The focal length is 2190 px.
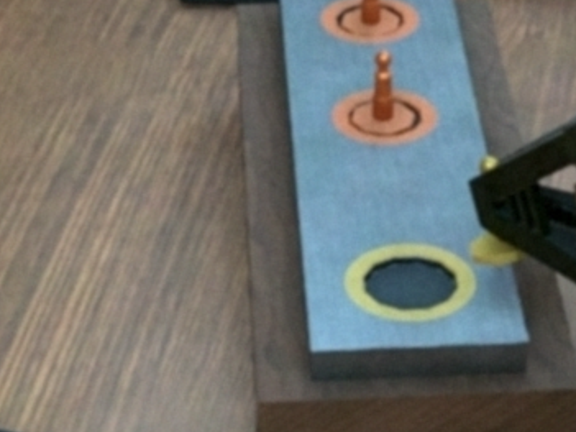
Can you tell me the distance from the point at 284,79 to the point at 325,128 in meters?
0.06

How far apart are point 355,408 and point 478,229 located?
81mm

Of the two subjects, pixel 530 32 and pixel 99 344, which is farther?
pixel 530 32

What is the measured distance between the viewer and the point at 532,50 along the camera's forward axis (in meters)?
0.89

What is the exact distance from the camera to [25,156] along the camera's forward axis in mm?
830

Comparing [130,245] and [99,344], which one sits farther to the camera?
[130,245]

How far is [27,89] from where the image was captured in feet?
2.86

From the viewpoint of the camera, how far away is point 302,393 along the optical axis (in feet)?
2.10

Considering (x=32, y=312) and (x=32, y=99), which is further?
(x=32, y=99)

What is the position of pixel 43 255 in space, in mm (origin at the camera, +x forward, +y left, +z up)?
(776, 86, -14)

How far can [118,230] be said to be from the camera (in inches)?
31.03

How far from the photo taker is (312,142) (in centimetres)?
73.0

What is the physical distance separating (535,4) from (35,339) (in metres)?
0.30

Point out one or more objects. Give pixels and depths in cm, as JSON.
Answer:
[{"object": "orange ball-tipped peg", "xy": [370, 115], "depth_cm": 74.4}]

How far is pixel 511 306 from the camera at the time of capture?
652 mm

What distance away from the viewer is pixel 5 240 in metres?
0.78

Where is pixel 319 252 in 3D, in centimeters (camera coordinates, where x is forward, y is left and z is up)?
(67.7, -1.0, -1.1)

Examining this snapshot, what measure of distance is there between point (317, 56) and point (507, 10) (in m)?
0.17
